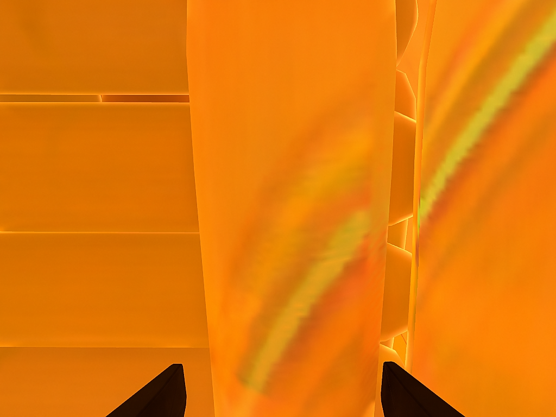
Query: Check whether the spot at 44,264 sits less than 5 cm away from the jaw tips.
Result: No.
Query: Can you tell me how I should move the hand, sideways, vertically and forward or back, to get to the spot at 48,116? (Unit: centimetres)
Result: Left 8.3 cm / up 7.4 cm / forward 4.4 cm.
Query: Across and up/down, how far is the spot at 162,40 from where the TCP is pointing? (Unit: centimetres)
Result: Left 3.8 cm / up 9.7 cm.
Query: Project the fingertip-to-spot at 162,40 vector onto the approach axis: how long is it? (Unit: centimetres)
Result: 3.5 cm.
